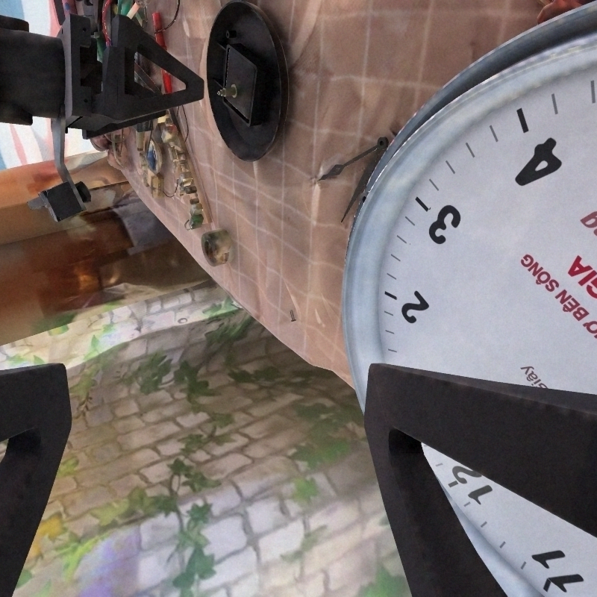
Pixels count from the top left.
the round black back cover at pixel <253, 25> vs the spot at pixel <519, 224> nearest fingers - the spot at pixel <519, 224>
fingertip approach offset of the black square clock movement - 14 inches
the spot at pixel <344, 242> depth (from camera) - 15 inches
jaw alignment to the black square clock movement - 0 inches to the right, 4 inches up
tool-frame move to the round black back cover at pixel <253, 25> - 1 inch to the right, 6 inches up, 14 inches forward
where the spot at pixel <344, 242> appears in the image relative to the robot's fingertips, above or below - above
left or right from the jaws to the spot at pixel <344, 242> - right
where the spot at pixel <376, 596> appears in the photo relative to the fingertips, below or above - below
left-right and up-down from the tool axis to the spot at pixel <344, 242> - 4 inches to the right, 1 inch down
